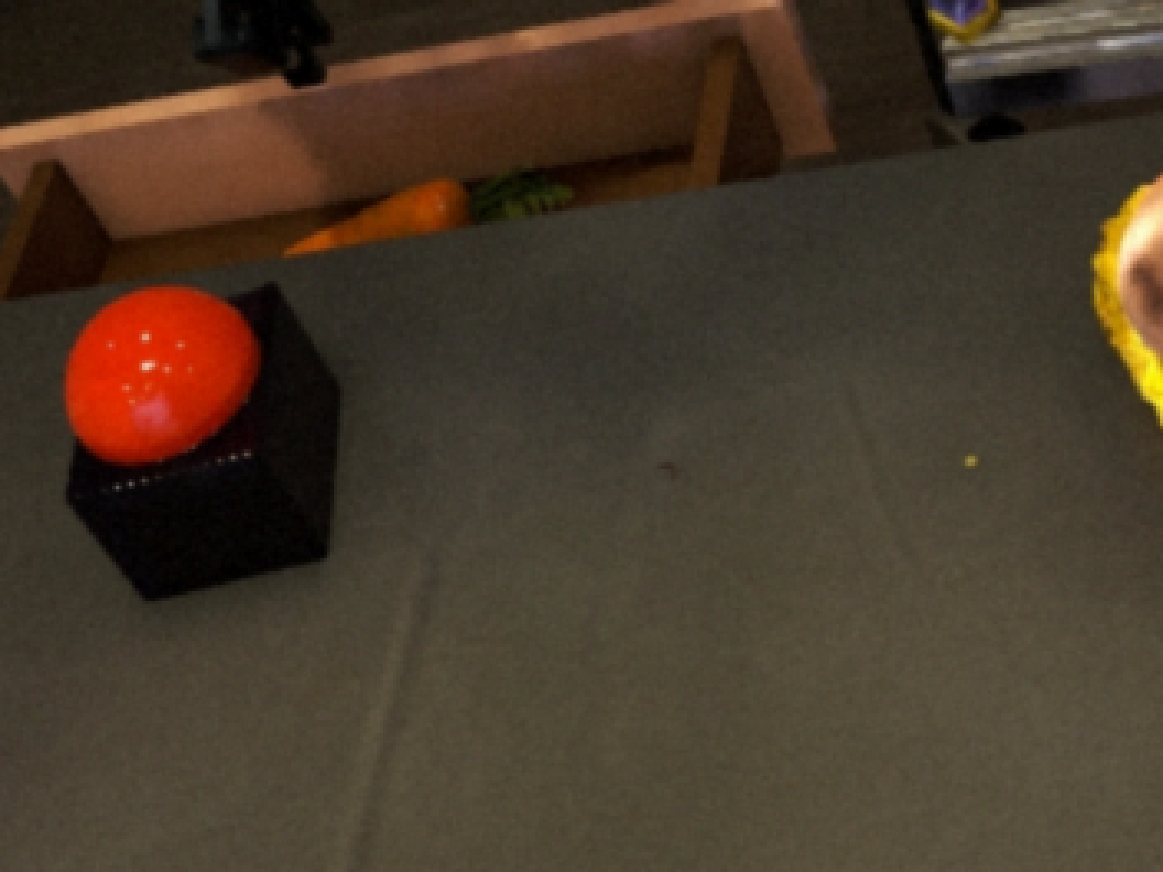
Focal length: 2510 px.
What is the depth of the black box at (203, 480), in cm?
113.1
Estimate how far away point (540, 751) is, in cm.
100.4
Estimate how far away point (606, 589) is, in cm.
104.5
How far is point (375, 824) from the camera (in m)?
1.009
